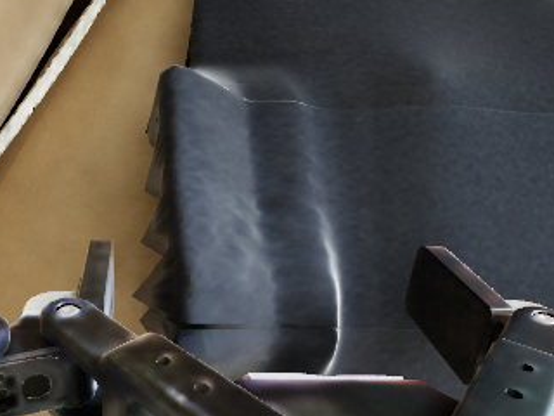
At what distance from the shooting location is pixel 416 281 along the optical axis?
0.552ft

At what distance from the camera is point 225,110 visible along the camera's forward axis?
0.180 m

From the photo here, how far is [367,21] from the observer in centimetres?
23.5

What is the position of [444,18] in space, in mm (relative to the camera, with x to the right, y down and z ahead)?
(62, -75, 244)

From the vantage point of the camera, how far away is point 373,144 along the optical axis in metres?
0.207

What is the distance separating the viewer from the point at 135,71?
253mm

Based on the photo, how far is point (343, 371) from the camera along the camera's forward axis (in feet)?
0.634

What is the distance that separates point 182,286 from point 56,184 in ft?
0.475

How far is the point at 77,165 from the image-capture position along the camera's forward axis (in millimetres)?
241

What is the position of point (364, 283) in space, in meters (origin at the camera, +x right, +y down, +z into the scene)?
(0.027, 0.027, 0.195)

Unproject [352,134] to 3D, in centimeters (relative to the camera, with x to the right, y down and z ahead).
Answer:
(2.4, -2.6, 20.8)

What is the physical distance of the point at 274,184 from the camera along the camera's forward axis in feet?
0.610

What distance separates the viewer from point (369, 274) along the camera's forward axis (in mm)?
196
